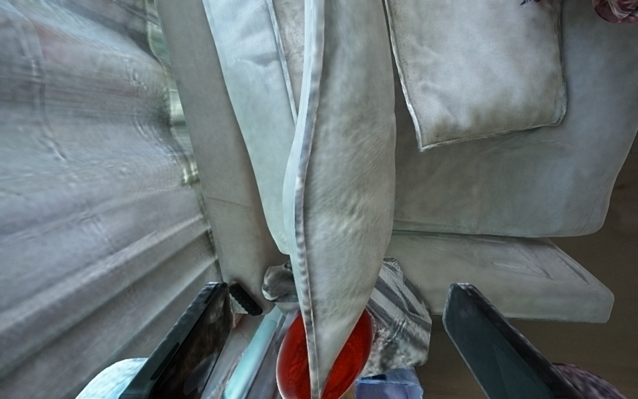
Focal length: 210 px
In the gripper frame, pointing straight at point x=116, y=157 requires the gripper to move up.
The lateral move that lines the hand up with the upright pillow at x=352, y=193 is 19 mm to the right.
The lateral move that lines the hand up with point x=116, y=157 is 333 mm to the left.
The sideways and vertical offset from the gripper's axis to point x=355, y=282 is 25 mm to the right and 64 mm down.
